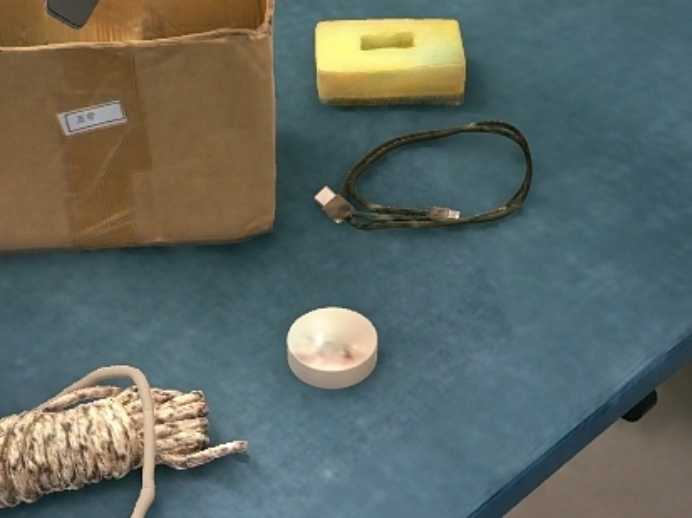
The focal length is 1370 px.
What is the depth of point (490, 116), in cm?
102.6
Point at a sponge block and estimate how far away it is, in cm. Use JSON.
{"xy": [397, 72], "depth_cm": 101.1}
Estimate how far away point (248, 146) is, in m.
0.85
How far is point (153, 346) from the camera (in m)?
0.82
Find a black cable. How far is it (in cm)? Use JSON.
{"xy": [346, 210], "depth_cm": 92.2}
